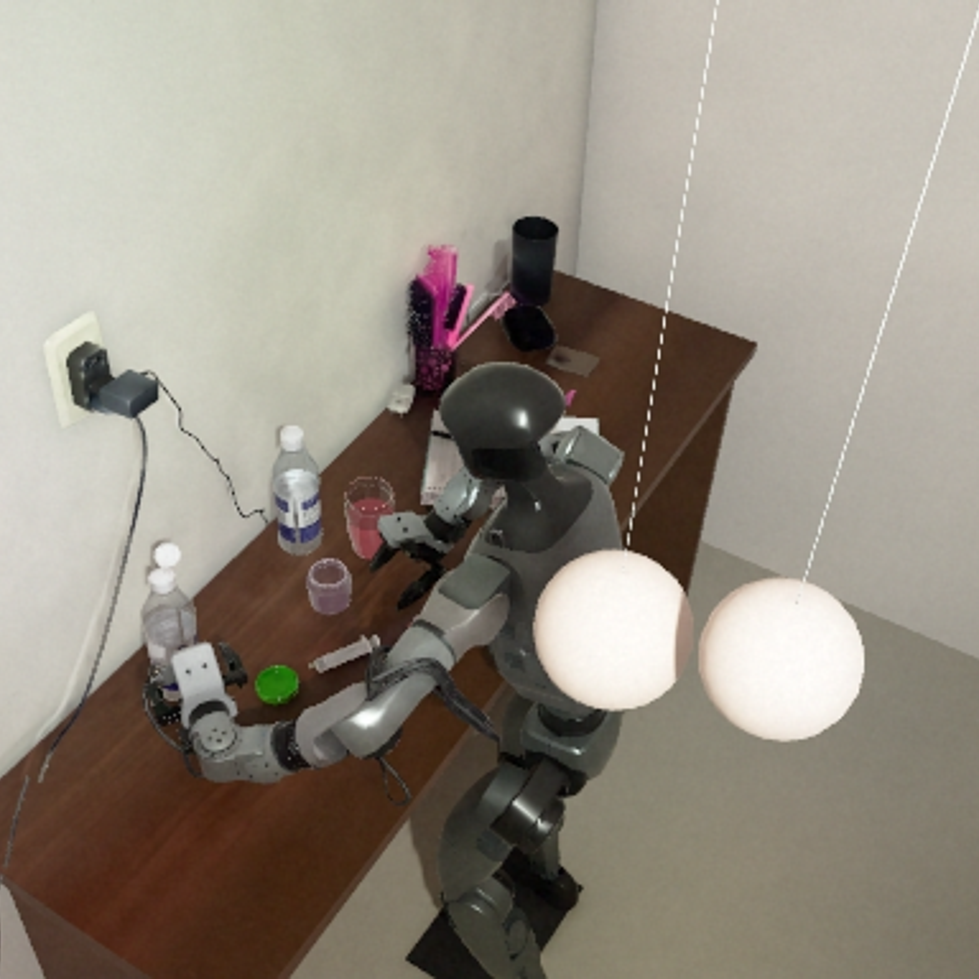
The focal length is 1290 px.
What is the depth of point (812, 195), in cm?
239.5
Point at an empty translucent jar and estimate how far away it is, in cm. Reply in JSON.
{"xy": [319, 582], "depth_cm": 187.5}
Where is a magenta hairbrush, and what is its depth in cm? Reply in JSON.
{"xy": [429, 332], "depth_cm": 212.7}
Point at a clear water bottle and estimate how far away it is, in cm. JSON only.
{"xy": [294, 475], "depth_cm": 182.2}
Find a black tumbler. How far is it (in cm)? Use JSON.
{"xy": [534, 284], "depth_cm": 239.2}
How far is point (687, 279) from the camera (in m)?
2.65
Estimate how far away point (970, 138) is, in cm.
218.5
